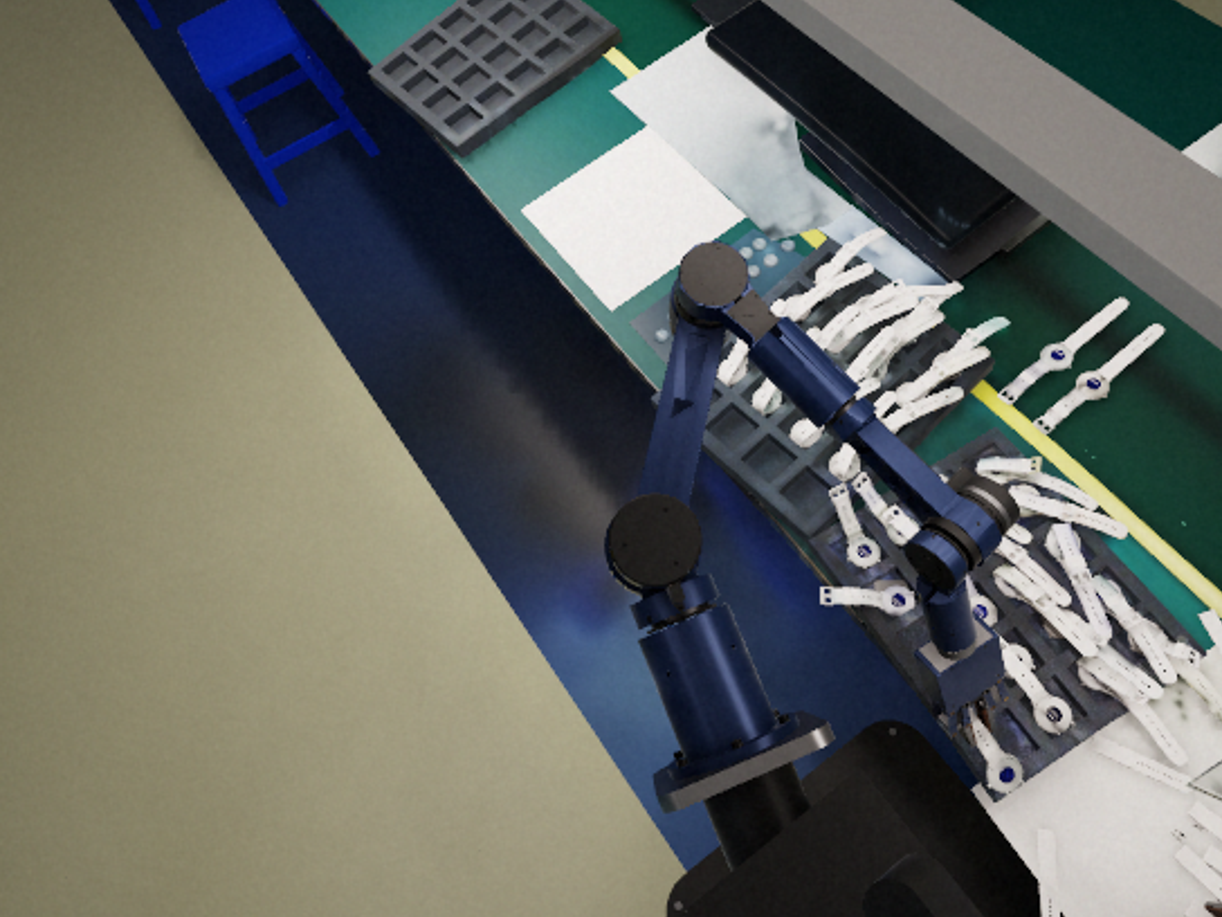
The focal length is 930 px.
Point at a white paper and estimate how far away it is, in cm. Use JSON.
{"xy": [603, 223], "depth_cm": 168.5}
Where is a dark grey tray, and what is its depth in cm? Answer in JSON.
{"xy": [537, 34], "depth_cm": 192.2}
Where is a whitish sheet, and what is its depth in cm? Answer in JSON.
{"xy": [728, 147], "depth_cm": 171.5}
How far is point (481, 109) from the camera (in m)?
1.817
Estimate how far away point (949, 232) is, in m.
1.494
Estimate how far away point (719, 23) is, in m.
1.783
